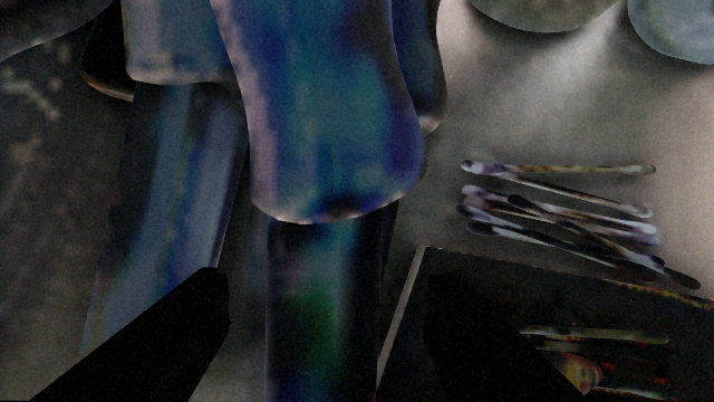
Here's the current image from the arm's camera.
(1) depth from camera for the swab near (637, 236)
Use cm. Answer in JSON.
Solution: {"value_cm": 10.8}
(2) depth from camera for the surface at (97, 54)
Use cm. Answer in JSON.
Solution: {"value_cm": 9.6}
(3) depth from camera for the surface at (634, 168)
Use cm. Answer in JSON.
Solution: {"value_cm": 11.0}
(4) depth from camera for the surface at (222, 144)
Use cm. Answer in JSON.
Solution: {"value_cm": 7.9}
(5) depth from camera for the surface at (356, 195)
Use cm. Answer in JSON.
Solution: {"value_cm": 4.4}
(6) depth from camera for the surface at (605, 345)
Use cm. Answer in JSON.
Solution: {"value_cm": 9.6}
